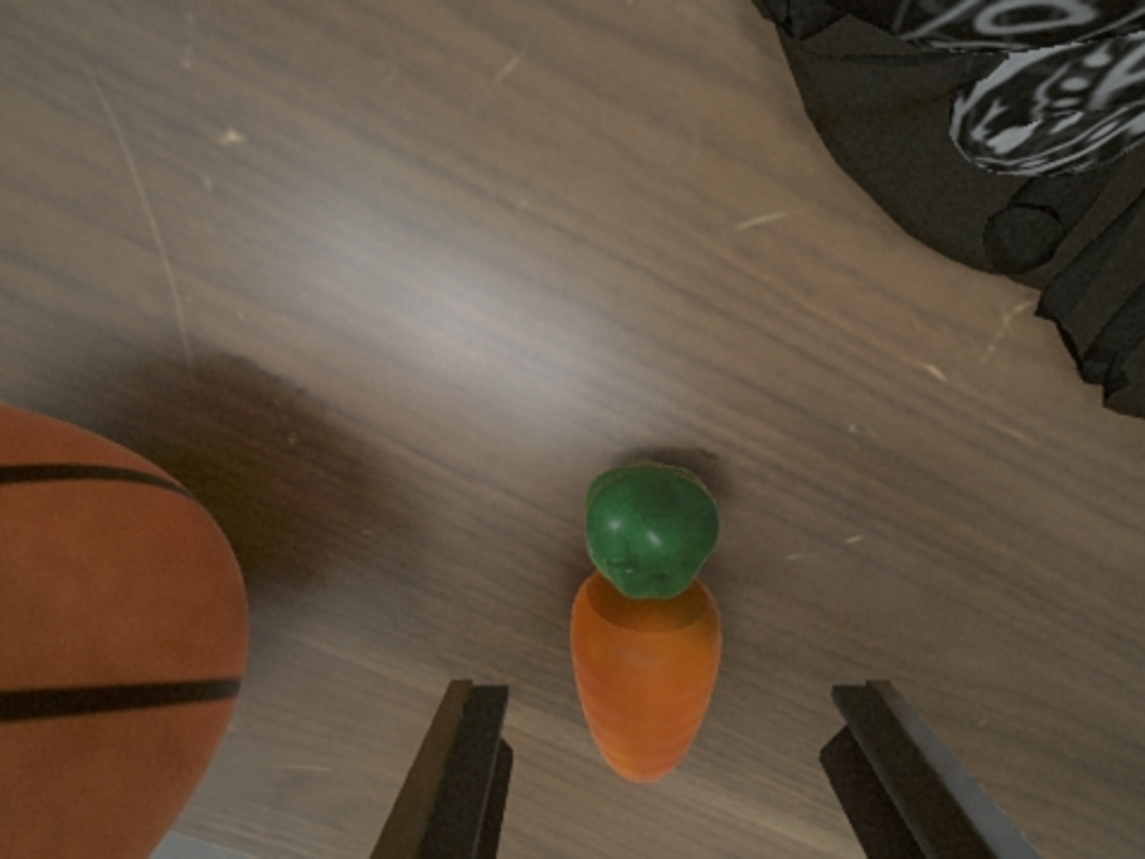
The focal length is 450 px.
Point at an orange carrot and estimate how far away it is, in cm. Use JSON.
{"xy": [645, 693], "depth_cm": 10.2}
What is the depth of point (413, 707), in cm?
15.4
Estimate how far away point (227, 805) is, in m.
0.17
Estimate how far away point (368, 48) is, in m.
0.10
